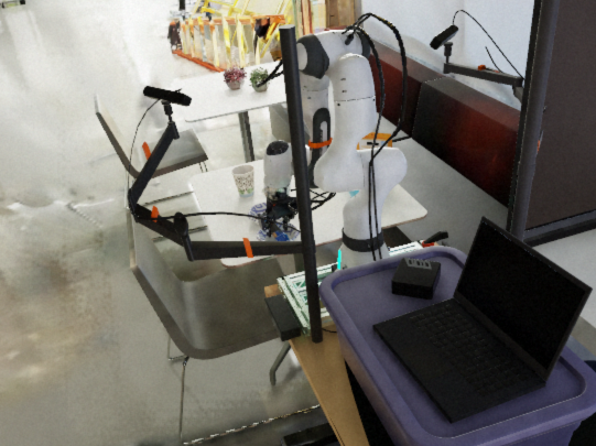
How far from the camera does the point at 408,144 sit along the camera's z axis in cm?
320.9

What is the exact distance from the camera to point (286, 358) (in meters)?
2.586

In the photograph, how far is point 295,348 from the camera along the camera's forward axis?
5.192 ft

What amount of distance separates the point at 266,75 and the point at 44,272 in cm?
174.6

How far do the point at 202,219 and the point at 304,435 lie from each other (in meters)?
1.908

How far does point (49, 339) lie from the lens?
9.376 feet

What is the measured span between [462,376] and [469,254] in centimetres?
29.1

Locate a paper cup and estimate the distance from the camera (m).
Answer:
[244, 187], 2.298 m

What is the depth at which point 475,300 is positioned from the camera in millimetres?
1292

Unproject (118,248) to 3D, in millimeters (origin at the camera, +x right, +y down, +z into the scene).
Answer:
(-1110, 157, 3542)

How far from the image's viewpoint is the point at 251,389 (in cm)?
244.6

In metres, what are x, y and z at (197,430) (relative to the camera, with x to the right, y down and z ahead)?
(-0.405, 0.837, 2.284)

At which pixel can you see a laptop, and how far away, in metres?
(470, 366), 1.166 metres

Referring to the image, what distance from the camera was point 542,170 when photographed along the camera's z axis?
5.323 feet

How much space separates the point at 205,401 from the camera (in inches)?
94.93

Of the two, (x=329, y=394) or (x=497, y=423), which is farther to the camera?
(x=329, y=394)

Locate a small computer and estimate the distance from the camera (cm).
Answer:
(409, 276), 140.9 cm

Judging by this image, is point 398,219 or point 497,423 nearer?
point 497,423

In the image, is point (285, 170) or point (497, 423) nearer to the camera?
point (497, 423)

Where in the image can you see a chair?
(213, 318)

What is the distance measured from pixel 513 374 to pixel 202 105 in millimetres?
2600

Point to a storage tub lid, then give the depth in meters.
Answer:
(549,405), 1.082 meters
